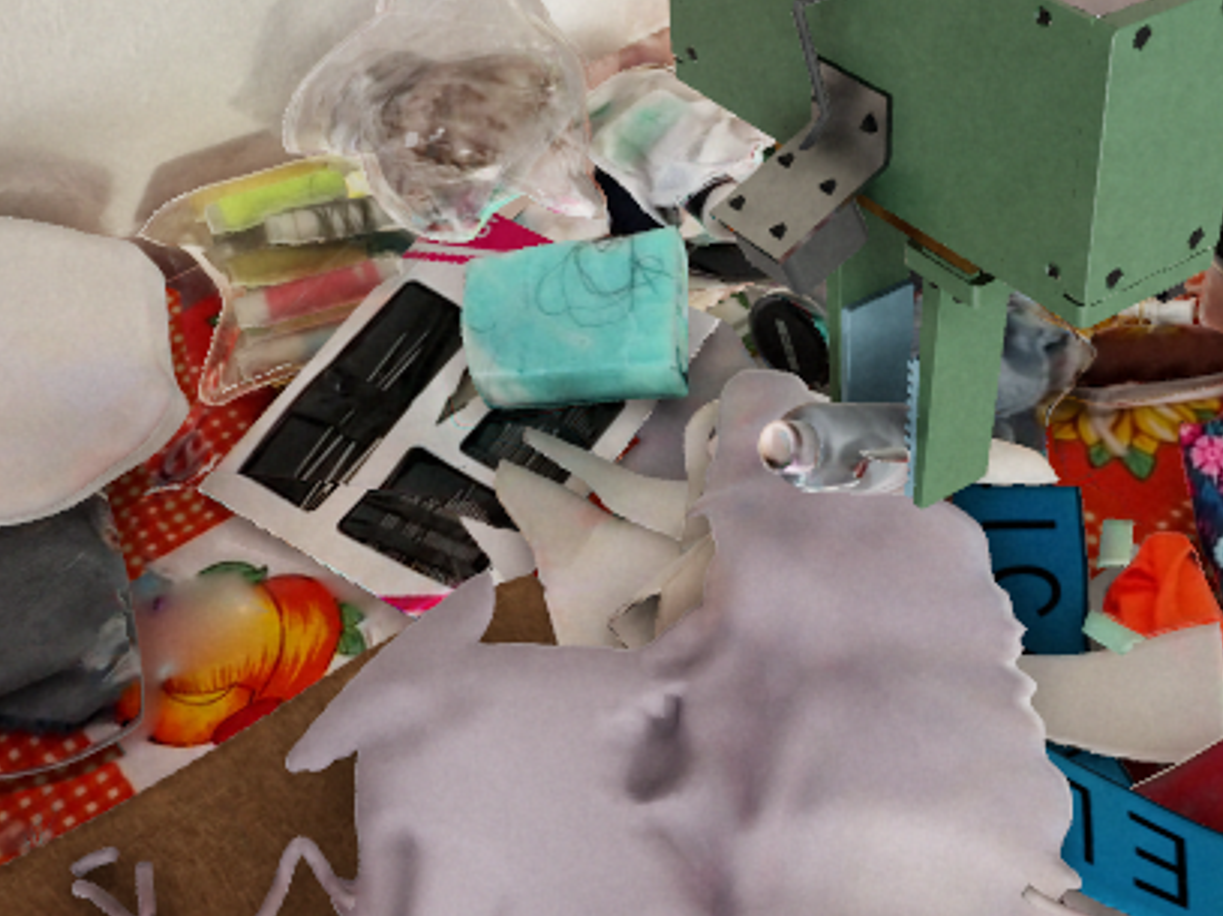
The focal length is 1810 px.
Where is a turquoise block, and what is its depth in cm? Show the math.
Location: (629, 331)
Edges: (463, 327), (687, 311)
Size in the image = √((687 - 463)² + (327 - 311)²) = 225 px
Physical size ≈ 8.3 cm
Distance = focal length · physical size / size in the image = 1810 · 8.3 / 225 = 66.8 cm
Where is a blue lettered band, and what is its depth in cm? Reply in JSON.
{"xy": [1104, 842], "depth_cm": 50.3}
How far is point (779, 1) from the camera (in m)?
0.433
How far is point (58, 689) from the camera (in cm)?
57.2
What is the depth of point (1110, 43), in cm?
34.9
